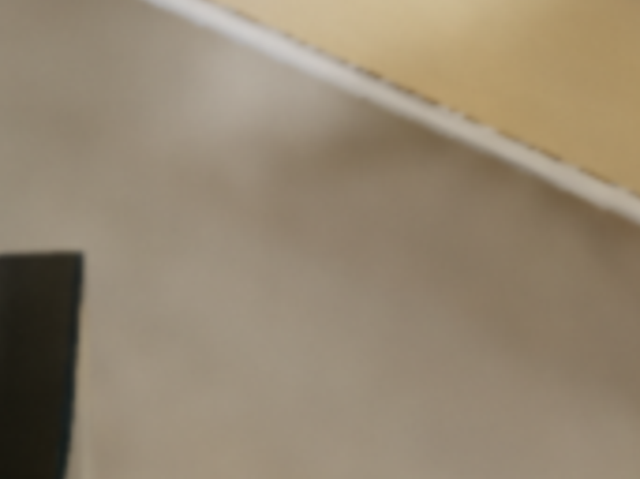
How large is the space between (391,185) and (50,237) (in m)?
0.120

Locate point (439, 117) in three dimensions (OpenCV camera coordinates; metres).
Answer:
(0.029, -0.030, 0.555)

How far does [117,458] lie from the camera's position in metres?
0.585

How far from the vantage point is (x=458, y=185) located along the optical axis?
70.5 cm

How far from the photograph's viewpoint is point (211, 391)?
0.612 m

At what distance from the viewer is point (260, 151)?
2.213 ft

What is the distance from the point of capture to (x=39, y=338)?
139 mm

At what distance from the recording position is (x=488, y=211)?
0.704m

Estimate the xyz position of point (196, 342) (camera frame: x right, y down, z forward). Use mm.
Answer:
(-34, 28, 620)

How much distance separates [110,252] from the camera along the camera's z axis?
0.625 metres

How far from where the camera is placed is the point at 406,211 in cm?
68.7

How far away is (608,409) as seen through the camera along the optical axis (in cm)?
67.5

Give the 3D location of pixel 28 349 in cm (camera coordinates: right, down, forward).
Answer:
(-1.8, 0.7, 13.7)

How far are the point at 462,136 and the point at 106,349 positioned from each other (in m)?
0.116
